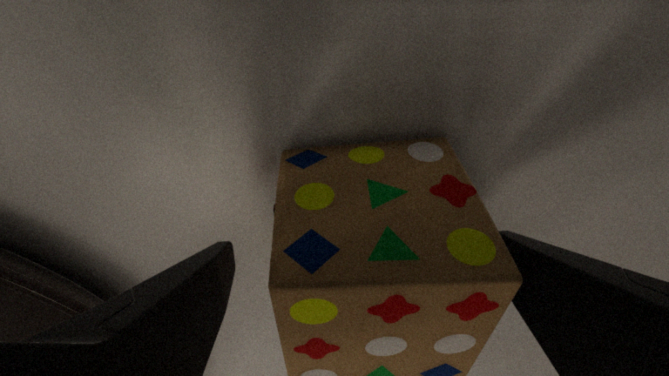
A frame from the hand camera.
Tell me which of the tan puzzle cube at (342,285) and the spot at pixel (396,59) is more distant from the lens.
the spot at pixel (396,59)
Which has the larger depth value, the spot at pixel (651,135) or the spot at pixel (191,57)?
the spot at pixel (651,135)
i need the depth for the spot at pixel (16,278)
12.7 centimetres
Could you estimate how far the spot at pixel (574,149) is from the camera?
12.0 centimetres
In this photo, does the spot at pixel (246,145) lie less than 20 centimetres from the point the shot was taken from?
yep
